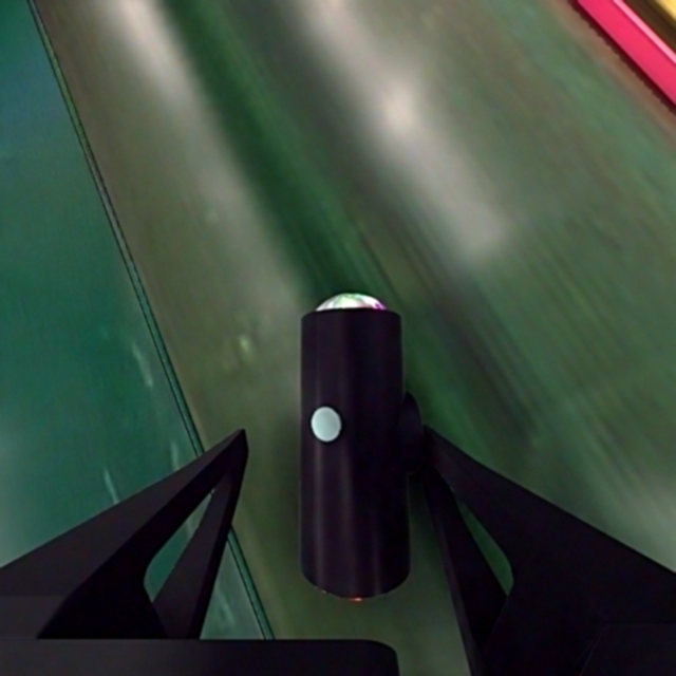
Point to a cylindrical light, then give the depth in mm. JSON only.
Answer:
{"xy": [379, 439], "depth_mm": 98}

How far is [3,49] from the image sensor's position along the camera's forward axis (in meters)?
0.217

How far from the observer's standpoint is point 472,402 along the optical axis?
0.132m

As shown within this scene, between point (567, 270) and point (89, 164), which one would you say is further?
point (89, 164)

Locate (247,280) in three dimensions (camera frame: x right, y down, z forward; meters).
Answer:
(-0.051, -0.033, 0.159)

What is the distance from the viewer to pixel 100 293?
0.173 metres

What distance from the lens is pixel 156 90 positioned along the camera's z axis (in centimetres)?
18.8

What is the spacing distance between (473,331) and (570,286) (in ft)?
0.159

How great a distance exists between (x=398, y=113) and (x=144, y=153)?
0.162 meters

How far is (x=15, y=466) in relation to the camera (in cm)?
16.6

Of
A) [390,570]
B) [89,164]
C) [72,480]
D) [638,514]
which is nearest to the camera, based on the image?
[390,570]

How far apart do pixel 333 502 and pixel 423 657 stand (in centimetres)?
9.6

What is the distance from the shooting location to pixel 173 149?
0.179 meters

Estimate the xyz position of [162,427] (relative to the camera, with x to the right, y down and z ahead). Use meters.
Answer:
(-0.097, 0.049, 0.154)

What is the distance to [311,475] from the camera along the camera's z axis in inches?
3.97

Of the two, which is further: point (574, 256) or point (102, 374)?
point (102, 374)

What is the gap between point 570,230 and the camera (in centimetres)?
13.4

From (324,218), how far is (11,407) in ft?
0.733
